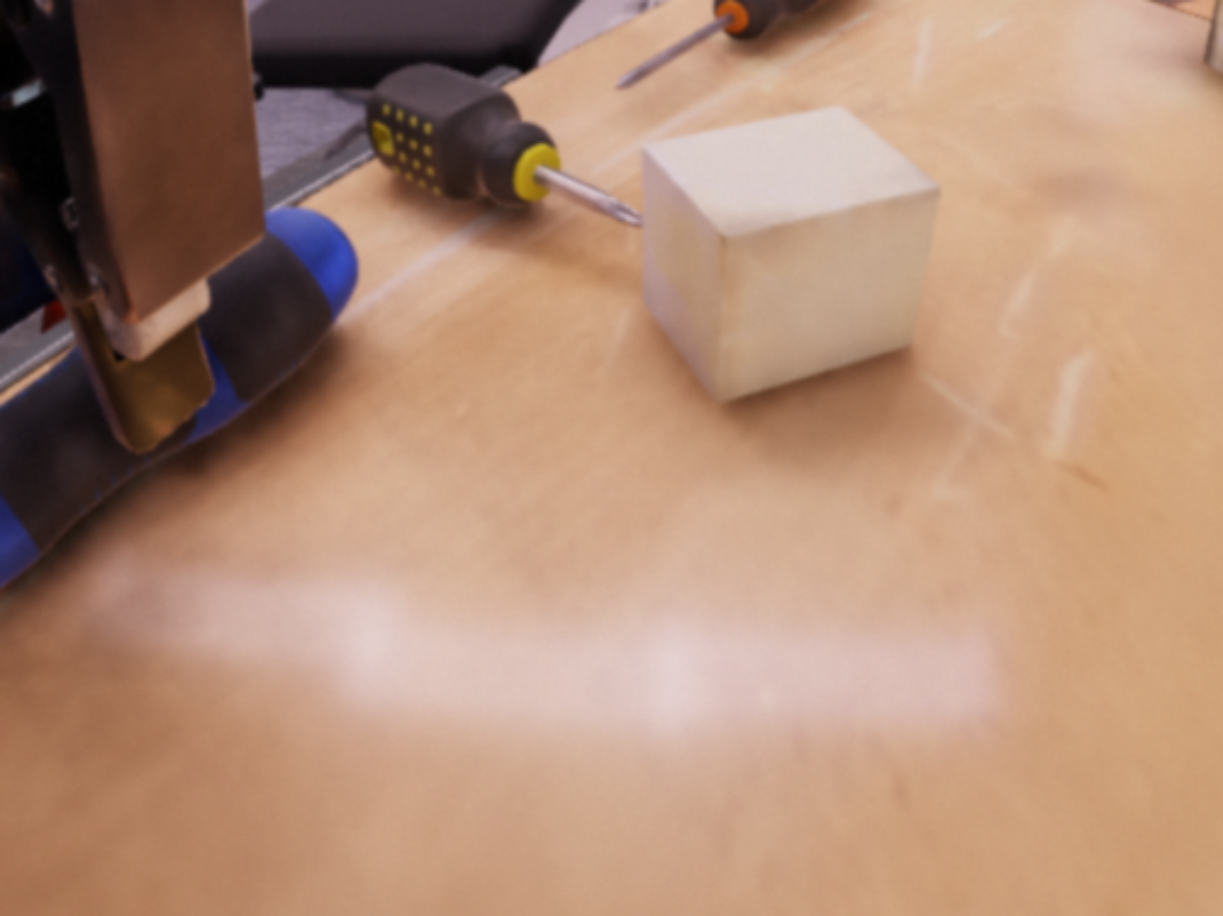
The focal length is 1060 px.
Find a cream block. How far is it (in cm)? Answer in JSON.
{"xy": [802, 264], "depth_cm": 21.0}
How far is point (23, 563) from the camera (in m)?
0.194
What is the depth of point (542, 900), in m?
0.149
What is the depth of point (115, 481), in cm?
20.8
